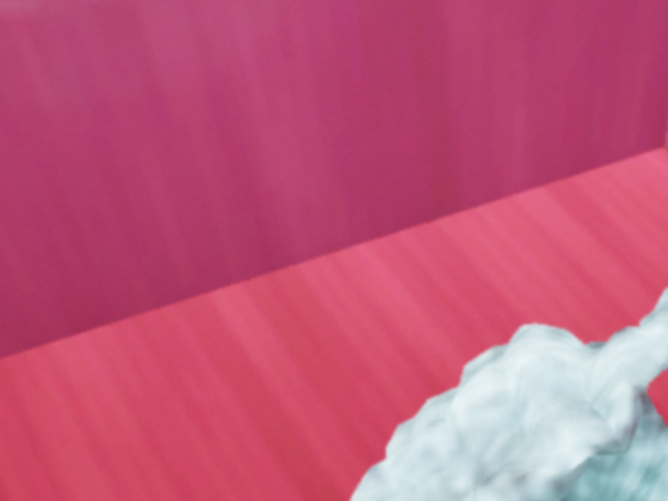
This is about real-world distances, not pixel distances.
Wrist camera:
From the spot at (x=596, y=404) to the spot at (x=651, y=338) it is 0.8 cm.
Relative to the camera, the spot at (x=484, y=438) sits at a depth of 10.3 cm.
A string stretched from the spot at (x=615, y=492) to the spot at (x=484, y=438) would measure 4.0 cm.
